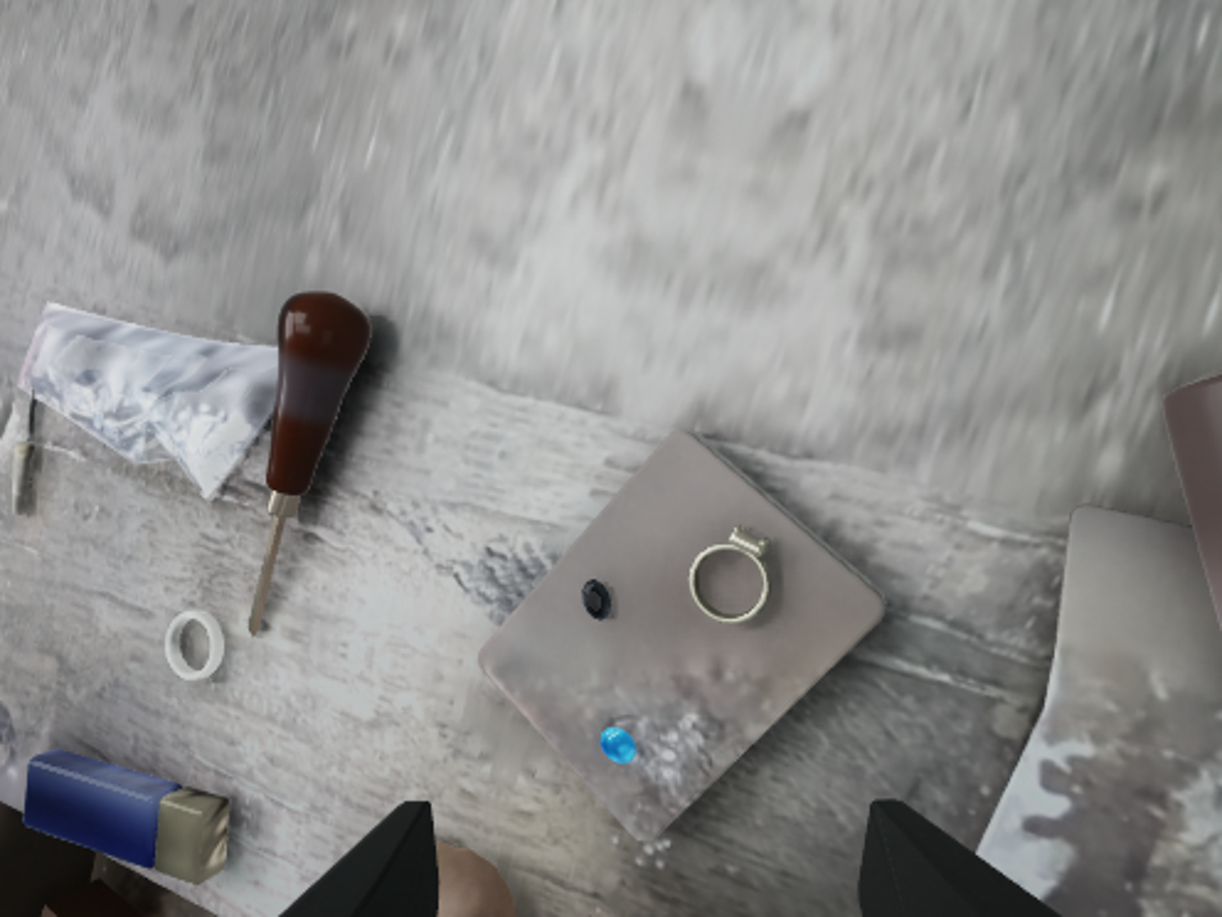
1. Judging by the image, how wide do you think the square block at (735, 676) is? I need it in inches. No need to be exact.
3 inches, roughly.
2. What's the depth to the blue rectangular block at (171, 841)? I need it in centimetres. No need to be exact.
22 centimetres from the camera.
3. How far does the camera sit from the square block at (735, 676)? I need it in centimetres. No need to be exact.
16 centimetres, roughly.
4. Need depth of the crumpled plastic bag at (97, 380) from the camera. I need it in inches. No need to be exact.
Its depth is about 10 inches.
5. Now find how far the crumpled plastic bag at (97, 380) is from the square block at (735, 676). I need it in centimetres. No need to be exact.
Somewhere around 23 centimetres.
